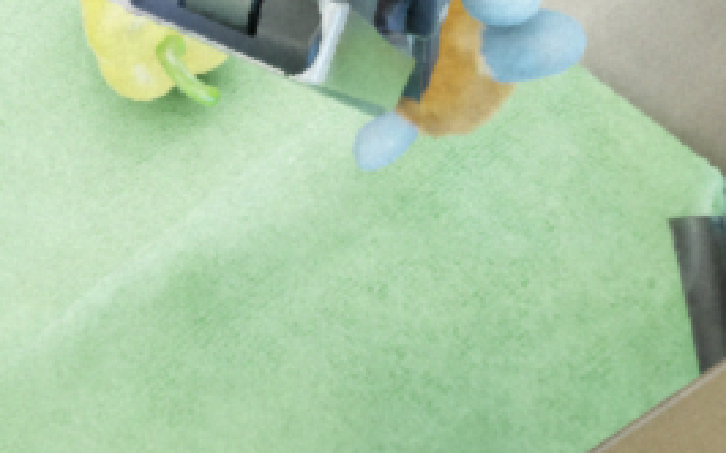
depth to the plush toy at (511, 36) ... 21 cm.
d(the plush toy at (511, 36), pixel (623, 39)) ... 14 cm.
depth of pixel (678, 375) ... 29 cm.
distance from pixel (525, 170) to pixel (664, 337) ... 6 cm.
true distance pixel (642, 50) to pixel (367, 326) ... 13 cm.
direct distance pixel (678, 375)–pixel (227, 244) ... 13 cm.
